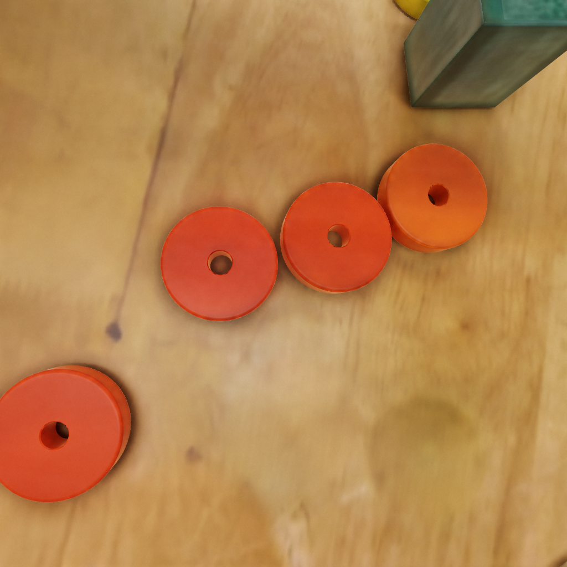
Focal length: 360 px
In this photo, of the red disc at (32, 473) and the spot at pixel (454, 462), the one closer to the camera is the red disc at (32, 473).
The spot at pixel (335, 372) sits 123 mm from the camera.
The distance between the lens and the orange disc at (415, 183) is 122 mm.
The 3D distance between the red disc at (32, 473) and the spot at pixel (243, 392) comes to 63 mm.
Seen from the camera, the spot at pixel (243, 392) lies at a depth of 119 mm.
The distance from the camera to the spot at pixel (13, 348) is 111 mm.
